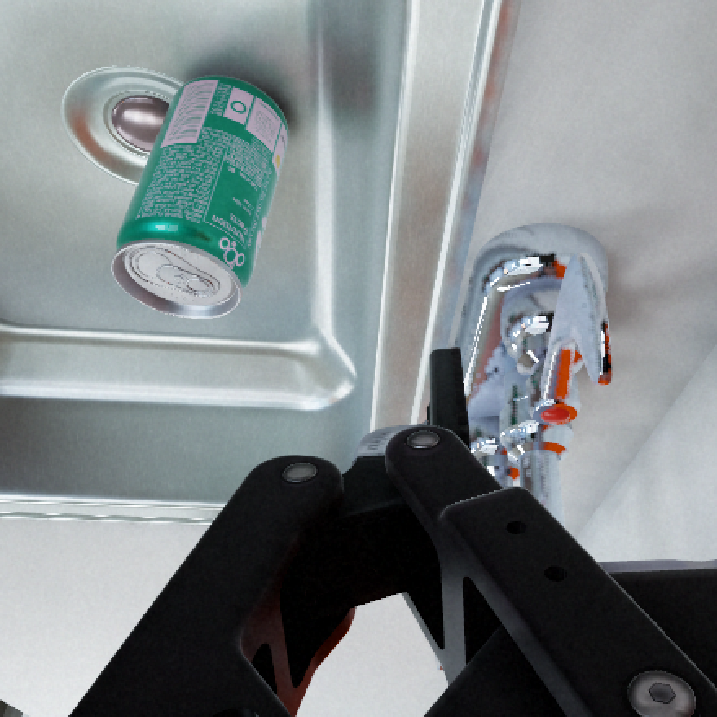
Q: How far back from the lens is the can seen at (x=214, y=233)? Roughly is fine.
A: 32 cm.
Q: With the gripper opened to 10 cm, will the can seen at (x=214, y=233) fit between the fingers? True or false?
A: True.
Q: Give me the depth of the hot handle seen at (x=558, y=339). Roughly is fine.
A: 25 cm.
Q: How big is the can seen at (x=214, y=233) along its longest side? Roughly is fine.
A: 11 cm.
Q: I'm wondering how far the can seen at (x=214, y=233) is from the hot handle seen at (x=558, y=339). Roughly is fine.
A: 16 cm.
